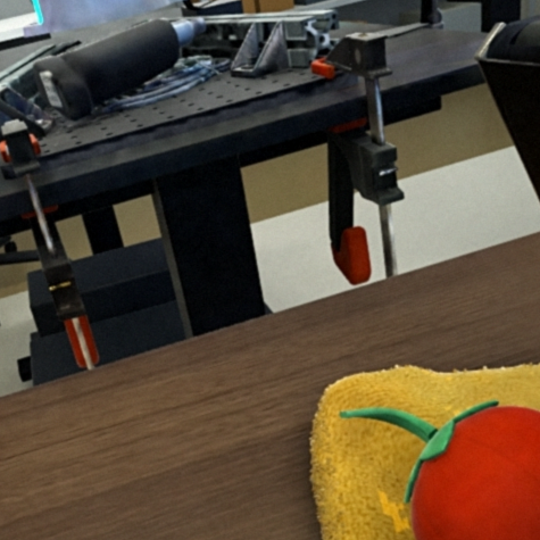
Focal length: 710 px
| longest extent of the dark grey cylinder at (74,86) | 147 millimeters |
| farther object (the dark grey cylinder at (74,86) | the red tomato) | the dark grey cylinder |
